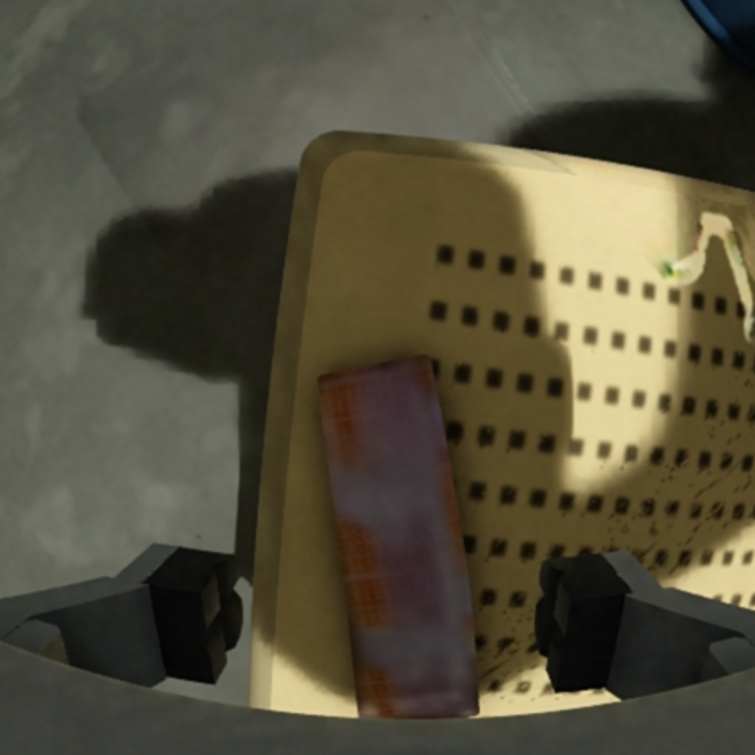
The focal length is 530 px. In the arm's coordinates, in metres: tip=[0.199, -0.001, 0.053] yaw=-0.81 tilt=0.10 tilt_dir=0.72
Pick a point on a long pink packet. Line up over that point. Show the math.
Long pink packet: pixel (385, 419)
Going straight down, the gripper lands at: (396, 488)
Error right in the image: about -0.003 m
Error up in the image: about 0.023 m
Image right, in the arm's axes = (cos(yaw), sin(yaw)) = (cos(-0.81), sin(-0.81)) = (0.689, -0.724)
Image up, in the arm's axes = (-sin(yaw), cos(yaw)) = (0.724, 0.689)
Move = error right * image right + error up * image up = -0.003 * (0.689, -0.724) + 0.023 * (0.724, 0.689) = (0.015, 0.018) m
New position = tip + move = (0.199, -0.001) + (0.015, 0.018) = (0.214, 0.017) m
Distance to move = sqrt(0.015^2 + 0.018^2) = 0.023 m
Lined up before moving (within 0.02 m)? 0.023 >= 0.02, so no
